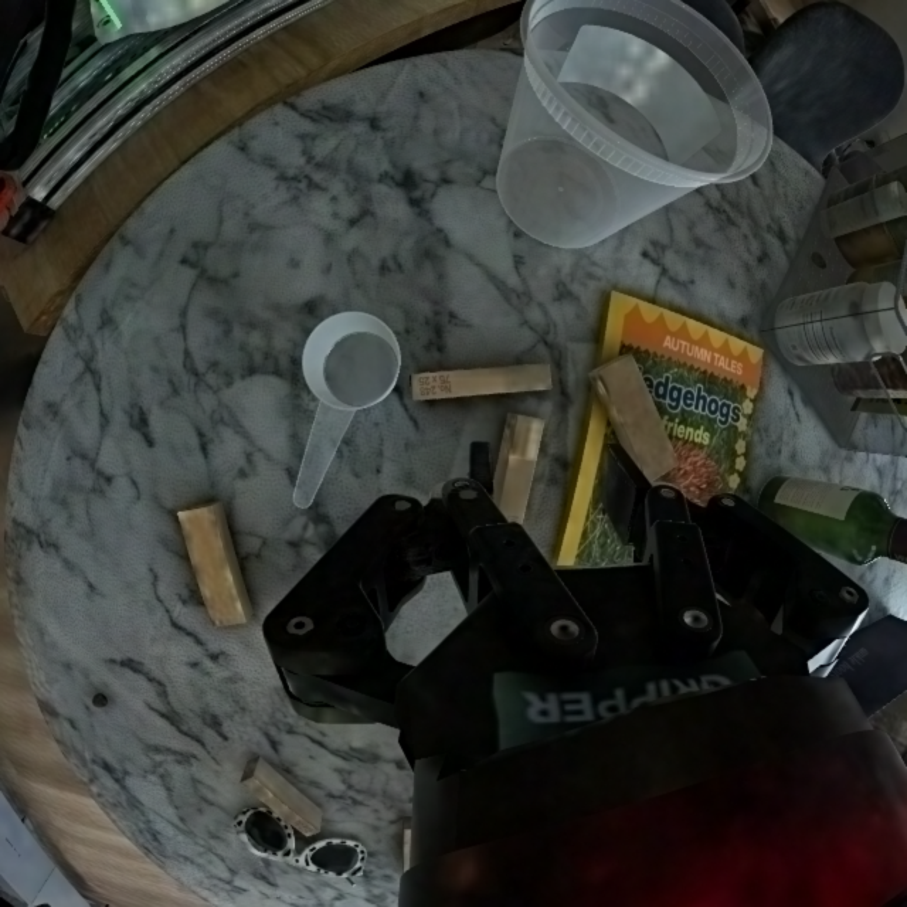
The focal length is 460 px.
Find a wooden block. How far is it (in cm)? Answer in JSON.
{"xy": [445, 389], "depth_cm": 23.5}
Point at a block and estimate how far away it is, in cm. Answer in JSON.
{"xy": [210, 550], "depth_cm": 23.9}
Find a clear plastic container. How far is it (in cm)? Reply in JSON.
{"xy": [645, 75], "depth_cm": 17.0}
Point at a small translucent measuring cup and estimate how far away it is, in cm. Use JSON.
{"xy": [333, 360], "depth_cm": 25.0}
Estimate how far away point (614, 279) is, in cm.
26.5
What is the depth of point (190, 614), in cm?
25.7
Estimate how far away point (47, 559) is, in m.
0.240
